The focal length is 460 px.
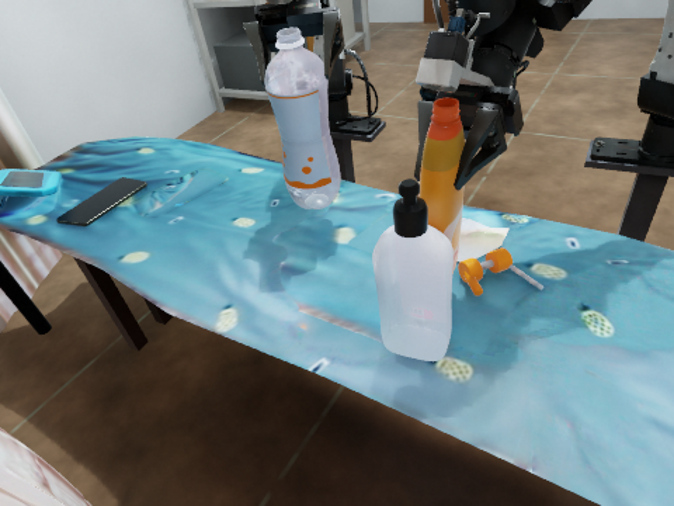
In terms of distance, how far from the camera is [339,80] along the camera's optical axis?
3.124 ft

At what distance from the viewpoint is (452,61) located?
1.339ft

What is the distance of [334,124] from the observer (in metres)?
1.031

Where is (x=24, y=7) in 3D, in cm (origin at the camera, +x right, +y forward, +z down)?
(-107.9, 154.0, -84.7)

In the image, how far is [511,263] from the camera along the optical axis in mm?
633

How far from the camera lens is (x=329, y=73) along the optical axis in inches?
24.48

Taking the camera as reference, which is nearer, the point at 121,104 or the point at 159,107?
the point at 121,104

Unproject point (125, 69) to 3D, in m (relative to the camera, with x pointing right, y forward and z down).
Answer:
(-0.905, 1.931, -0.786)

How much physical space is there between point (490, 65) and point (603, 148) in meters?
0.465

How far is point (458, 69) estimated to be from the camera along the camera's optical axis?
16.51 inches

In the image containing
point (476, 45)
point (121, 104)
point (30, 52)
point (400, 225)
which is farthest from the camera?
point (121, 104)

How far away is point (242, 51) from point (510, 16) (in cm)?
194.4

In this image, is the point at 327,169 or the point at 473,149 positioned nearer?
the point at 473,149

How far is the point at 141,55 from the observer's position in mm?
1983

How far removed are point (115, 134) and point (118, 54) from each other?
328 mm

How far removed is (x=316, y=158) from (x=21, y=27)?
1.514 metres

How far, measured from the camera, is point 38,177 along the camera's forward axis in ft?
3.210

